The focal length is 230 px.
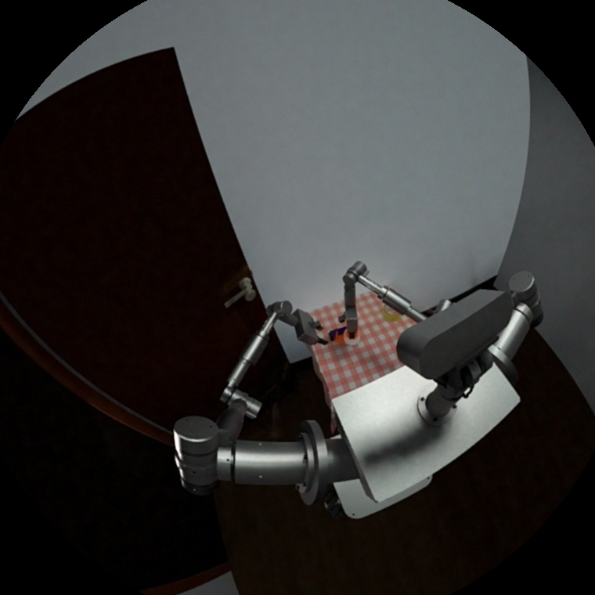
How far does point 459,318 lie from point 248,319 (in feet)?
3.07

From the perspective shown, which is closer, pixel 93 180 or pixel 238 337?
pixel 93 180

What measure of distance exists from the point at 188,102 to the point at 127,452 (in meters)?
1.39

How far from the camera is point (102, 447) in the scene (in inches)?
21.77

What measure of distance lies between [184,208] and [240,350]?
0.70 m

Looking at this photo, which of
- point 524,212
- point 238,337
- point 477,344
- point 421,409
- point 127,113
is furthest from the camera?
point 524,212

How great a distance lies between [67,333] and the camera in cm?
46.9

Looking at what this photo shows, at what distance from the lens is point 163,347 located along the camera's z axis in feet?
2.52

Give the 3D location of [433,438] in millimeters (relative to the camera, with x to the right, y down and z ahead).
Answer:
(197, 203, 249)

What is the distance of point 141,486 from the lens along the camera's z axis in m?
0.62

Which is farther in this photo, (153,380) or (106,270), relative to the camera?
(153,380)

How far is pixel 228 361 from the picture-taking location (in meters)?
1.05

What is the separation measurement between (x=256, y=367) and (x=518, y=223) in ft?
8.12

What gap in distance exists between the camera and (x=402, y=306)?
2.405 ft

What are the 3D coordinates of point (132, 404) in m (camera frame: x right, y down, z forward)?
(-0.703, 0.455, 0.730)

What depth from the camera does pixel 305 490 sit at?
0.28 metres

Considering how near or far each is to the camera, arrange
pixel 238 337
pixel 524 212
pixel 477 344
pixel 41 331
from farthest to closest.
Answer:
pixel 524 212, pixel 238 337, pixel 41 331, pixel 477 344

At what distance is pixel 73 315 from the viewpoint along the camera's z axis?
473mm

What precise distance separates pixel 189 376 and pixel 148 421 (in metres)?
0.46

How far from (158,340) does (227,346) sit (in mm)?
335

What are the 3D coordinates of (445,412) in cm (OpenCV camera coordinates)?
(21.9, 17.0, 26.1)

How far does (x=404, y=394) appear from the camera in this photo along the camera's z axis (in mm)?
311

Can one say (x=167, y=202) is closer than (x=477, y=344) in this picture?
No
